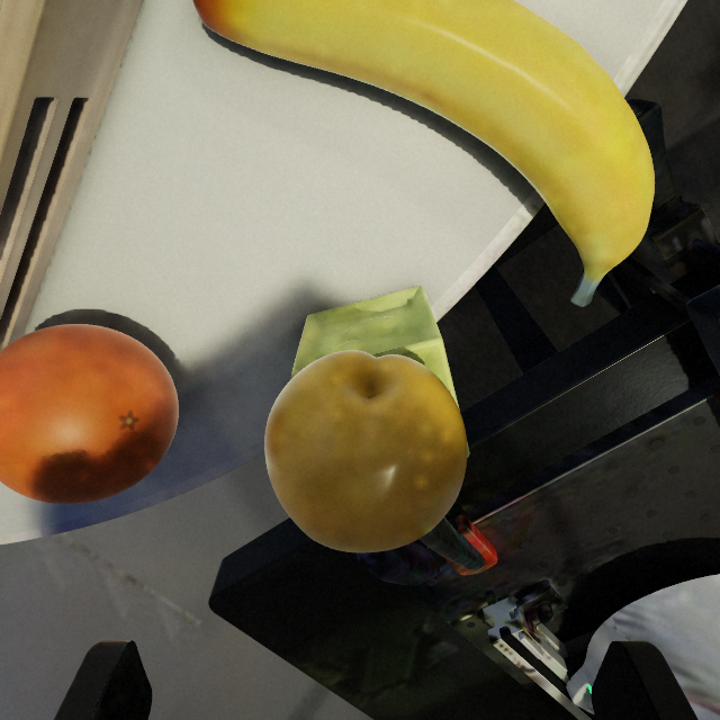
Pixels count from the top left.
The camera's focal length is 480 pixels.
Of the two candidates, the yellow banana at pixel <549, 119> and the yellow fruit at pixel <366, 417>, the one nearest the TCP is the yellow fruit.
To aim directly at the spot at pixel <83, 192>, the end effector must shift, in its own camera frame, up.
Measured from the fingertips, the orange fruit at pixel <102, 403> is 5in away.
